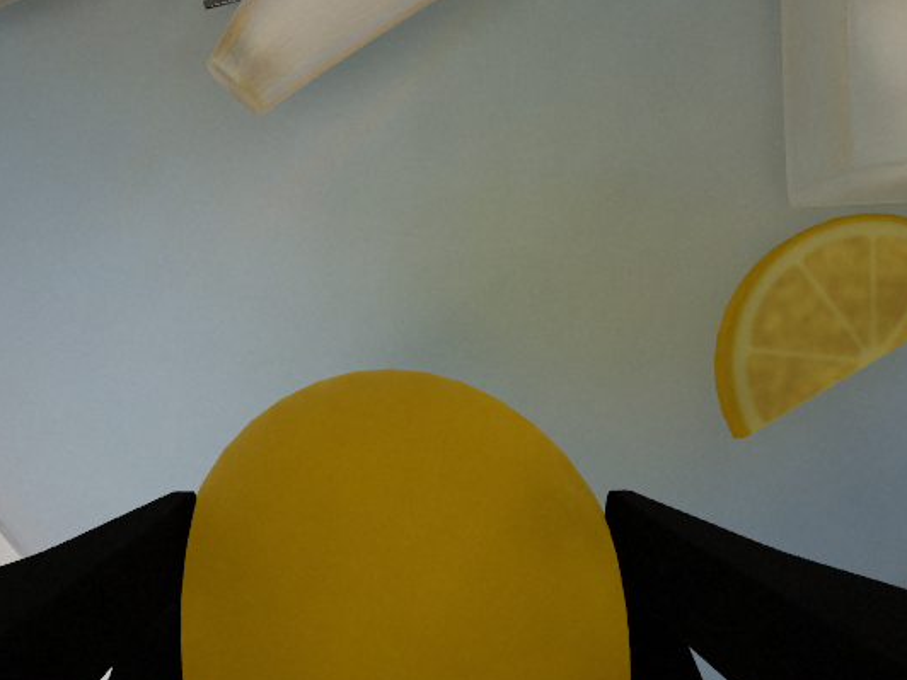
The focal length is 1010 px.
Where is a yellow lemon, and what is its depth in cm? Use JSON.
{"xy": [432, 605], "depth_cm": 9.5}
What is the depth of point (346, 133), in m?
0.19
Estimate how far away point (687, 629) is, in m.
0.09
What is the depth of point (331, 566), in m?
0.10
